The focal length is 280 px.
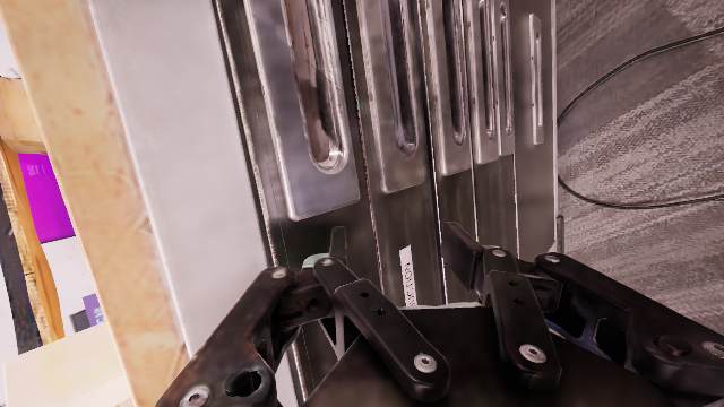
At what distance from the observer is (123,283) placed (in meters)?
0.097

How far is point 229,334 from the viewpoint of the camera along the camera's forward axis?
0.075m

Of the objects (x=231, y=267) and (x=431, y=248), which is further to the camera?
(x=431, y=248)

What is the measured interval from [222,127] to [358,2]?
120 millimetres

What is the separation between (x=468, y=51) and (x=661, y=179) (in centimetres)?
64.6

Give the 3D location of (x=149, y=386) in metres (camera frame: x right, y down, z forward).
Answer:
(-0.079, 0.068, 0.103)

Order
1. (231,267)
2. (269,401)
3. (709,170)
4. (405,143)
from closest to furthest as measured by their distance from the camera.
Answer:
(269,401), (231,267), (405,143), (709,170)

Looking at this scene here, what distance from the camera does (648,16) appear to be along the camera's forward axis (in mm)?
562

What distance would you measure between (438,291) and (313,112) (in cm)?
18.8

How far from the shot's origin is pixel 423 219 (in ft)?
0.758

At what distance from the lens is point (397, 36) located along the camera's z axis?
0.665 ft

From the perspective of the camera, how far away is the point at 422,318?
83mm

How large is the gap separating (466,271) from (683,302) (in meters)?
0.853

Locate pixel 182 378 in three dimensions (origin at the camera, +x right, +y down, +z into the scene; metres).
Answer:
(-0.041, 0.040, 0.063)

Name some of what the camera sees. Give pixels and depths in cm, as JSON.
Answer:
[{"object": "drawer", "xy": [396, 171], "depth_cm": 19.7}]

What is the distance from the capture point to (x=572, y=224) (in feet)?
2.401

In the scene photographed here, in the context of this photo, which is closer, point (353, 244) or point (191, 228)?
point (191, 228)

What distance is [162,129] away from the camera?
10.3 cm
